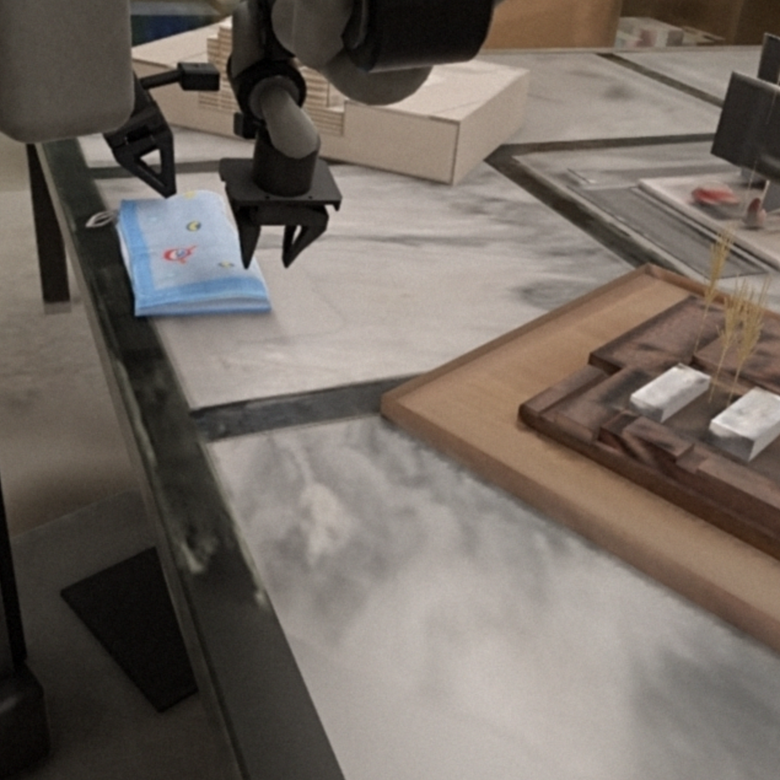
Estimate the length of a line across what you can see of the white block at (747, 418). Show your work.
Real span ≈ 4.0 cm
Edges: (734, 403), (769, 443)
Apparent span = √((769 − 734)² + (443 − 403)²) = 53 px
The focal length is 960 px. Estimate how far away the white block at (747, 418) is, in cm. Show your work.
Depth = focal length × real span ÷ apparent span = 960 × 4.0 ÷ 53 = 72.5 cm
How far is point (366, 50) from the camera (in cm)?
48.7
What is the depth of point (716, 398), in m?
0.79
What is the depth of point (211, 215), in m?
1.07
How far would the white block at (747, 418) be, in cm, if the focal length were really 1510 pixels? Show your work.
Depth = focal length × real span ÷ apparent span = 1510 × 4.0 ÷ 53 = 114.0 cm
